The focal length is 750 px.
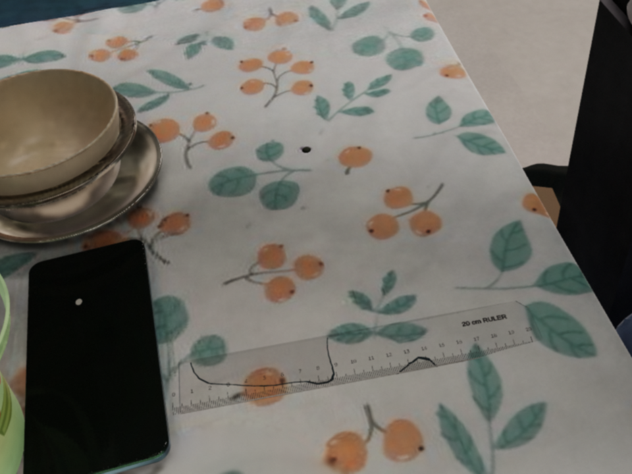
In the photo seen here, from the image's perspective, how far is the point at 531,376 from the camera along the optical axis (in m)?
0.397

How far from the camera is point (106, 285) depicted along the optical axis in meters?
0.464

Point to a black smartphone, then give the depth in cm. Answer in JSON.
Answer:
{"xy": [69, 413], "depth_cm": 40.2}

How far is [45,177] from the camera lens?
0.465 m

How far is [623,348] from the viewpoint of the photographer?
406mm

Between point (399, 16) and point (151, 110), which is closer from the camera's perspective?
point (151, 110)

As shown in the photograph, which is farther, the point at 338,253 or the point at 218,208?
the point at 218,208

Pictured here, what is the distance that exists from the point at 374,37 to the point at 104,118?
245 millimetres

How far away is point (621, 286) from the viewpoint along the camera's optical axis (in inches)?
28.90

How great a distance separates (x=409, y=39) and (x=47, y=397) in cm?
41.1

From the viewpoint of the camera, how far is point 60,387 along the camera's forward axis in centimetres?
41.5

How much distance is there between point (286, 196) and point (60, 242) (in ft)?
0.507

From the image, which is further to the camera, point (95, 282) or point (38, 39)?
point (38, 39)

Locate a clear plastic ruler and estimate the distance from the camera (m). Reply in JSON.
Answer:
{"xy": [251, 378], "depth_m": 0.413}

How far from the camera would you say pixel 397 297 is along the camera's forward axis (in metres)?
0.444

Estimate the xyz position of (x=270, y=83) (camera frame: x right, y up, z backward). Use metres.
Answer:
(-0.037, 0.126, -0.614)

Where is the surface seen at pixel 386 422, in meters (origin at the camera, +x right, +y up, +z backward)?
(0.036, -0.096, -0.388)

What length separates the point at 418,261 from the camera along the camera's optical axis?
1.517ft

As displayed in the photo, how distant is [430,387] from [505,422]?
0.043 m
